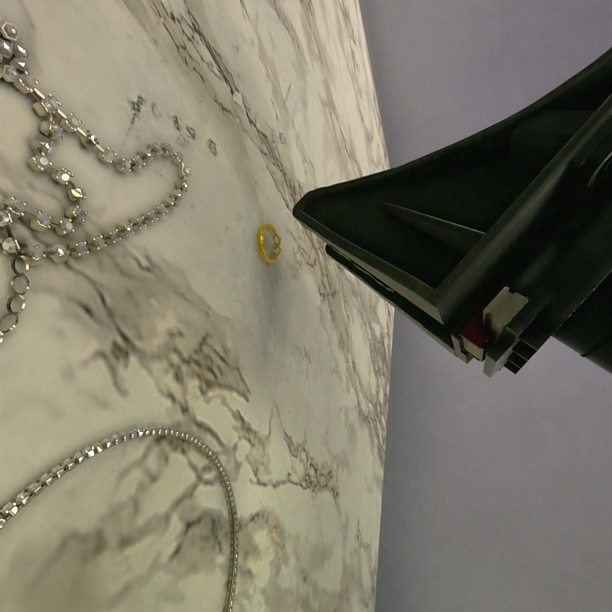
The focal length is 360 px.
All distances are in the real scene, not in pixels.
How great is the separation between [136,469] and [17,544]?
0.03 meters

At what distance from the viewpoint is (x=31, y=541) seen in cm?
7.3

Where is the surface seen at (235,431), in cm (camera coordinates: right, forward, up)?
(-2.8, 14.1, -5.0)

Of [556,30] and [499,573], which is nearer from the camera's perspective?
[499,573]

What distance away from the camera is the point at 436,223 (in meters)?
0.11

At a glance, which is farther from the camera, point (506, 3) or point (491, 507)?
point (506, 3)

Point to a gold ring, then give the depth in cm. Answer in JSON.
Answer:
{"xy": [259, 235], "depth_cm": 16.4}

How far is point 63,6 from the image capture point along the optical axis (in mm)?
86

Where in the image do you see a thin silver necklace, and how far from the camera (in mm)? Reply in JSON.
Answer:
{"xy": [104, 444], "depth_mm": 87}

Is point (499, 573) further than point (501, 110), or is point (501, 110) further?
point (501, 110)

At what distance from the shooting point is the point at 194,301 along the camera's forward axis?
0.405 ft

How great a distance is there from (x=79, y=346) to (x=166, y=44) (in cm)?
10.3

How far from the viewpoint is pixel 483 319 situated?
100 mm

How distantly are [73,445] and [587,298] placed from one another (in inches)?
5.44

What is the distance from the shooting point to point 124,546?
92mm

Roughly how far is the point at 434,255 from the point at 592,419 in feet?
1.33

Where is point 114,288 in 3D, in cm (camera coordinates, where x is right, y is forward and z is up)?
(-5.1, 9.4, 0.5)

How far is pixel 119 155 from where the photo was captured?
9.9cm

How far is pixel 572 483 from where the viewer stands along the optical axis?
0.36 metres
